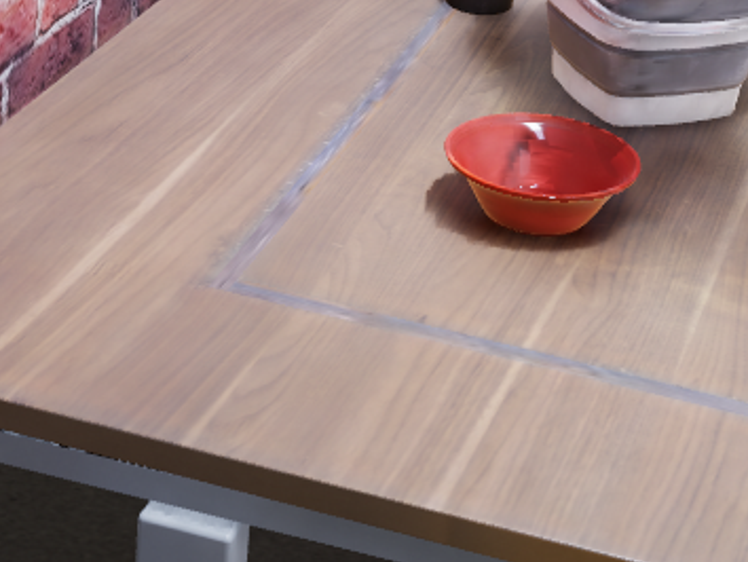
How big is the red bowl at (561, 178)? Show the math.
True span ≈ 14.4 cm
Edge pixels: (454, 168), (633, 182)
Span in the image = sqrt((633 - 454)^2 + (182 - 168)^2) = 180 px
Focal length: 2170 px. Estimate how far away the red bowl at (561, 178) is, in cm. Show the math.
Distance from the camera = focal length * true span / span in the image = 2170 * 14.4 / 180 = 173.6 cm
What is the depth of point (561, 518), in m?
1.393
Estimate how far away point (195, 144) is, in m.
1.866
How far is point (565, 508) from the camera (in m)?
1.404
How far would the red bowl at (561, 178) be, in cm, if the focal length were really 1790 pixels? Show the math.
Distance from the camera = focal length * true span / span in the image = 1790 * 14.4 / 180 = 143.2 cm
